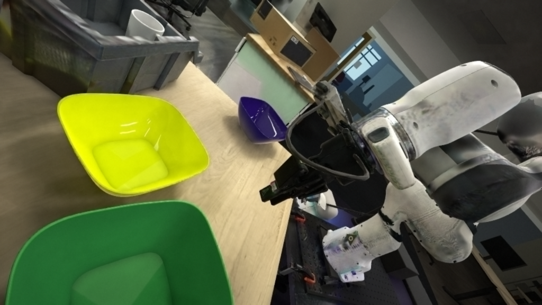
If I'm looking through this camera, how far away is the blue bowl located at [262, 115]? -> 82.9 centimeters
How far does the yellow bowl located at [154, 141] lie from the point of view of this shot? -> 44.9 centimeters
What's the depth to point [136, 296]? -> 27.4 centimeters
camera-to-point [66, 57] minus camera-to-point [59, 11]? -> 5.3 centimeters
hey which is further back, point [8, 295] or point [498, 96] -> Point [498, 96]
